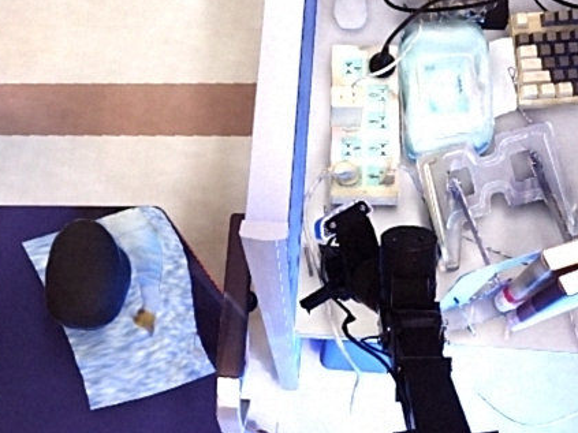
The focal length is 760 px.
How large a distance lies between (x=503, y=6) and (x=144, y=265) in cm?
71.4

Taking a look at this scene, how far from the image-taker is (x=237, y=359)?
3.600ft

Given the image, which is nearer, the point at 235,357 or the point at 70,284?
the point at 235,357

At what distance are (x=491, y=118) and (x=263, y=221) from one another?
0.574 meters

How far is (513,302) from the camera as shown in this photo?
3.069 feet

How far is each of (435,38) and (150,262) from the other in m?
0.605

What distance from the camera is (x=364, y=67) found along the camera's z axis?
109.4cm

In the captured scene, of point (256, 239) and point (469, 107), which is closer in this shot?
point (256, 239)

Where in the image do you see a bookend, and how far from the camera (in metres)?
(446, 206), 1.027 metres

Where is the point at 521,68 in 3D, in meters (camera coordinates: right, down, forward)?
(0.326, -0.207, 1.084)

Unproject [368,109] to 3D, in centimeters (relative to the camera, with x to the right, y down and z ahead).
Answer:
(11.1, -14.9, 107.3)

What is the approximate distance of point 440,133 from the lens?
1038 mm

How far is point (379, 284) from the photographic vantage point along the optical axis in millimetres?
892

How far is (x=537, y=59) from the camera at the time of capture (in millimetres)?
1084

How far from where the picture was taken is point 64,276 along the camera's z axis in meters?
1.170

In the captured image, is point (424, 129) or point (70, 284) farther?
point (70, 284)

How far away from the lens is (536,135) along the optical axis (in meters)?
1.033

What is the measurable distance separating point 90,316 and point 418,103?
1.952ft

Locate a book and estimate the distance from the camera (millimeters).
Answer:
(554, 299), 810 millimeters
